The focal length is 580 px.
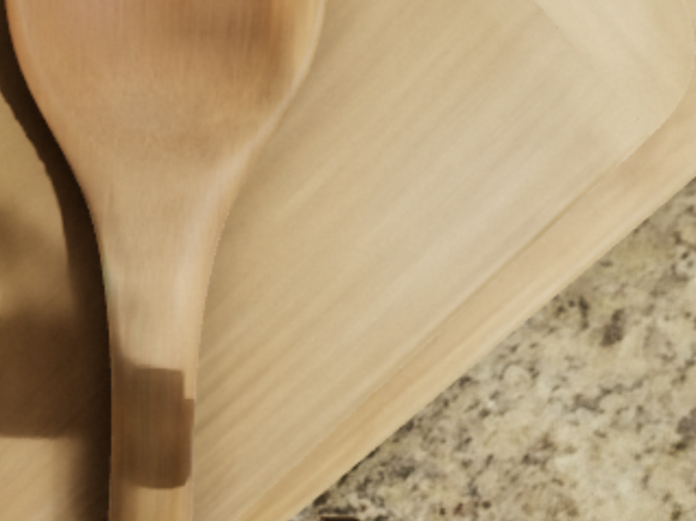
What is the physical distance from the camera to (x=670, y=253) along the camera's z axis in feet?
0.754

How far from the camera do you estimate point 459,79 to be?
0.160 metres

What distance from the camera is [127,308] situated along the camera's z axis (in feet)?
0.395

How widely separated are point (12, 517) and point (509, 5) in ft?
0.611

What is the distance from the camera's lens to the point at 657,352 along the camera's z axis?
23.5 centimetres

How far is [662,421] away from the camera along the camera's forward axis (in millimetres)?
241

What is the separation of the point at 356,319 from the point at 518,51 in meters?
0.078

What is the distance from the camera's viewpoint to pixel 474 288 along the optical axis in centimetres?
17.1

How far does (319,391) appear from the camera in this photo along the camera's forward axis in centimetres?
16.3

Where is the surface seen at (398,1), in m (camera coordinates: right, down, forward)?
(0.009, -0.064, 0.152)

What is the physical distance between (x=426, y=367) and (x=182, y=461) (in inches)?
3.33

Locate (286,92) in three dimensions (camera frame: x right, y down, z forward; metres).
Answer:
(-0.015, -0.036, 0.126)

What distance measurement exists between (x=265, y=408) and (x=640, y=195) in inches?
4.96

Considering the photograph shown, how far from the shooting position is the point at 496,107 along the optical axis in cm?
16.5

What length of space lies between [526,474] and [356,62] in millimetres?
155

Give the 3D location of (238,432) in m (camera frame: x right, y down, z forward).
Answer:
(-0.032, 0.047, 0.158)

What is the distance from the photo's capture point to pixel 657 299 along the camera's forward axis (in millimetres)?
232
